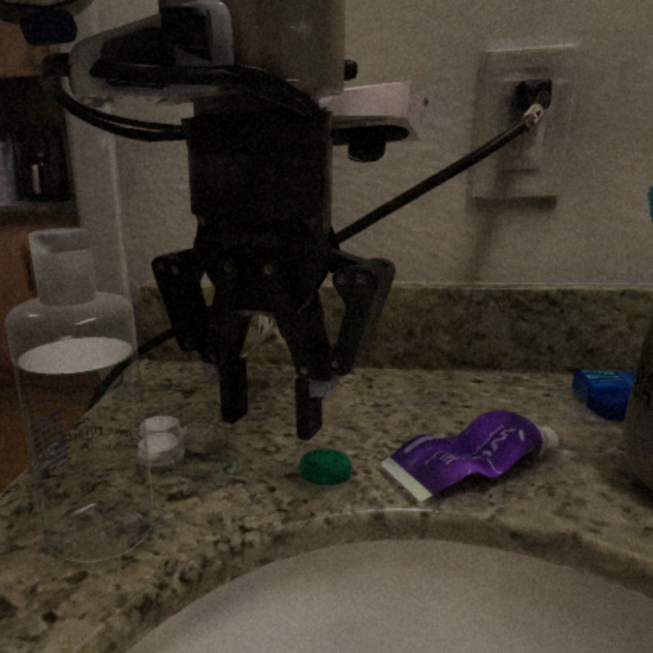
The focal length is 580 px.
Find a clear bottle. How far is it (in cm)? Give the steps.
Position in the image: (89, 396)
Opposite edges: (25, 434), (144, 421)
Span in the image = sqrt((144 - 25)^2 + (434 - 421)^2) = 120 px
Physical span: about 5.5 cm
Depth = focal length * physical span / span in the image = 580 * 5.5 / 120 = 26.6 cm
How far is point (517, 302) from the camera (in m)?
0.495
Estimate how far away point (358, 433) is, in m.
0.416
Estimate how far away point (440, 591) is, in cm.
34.7
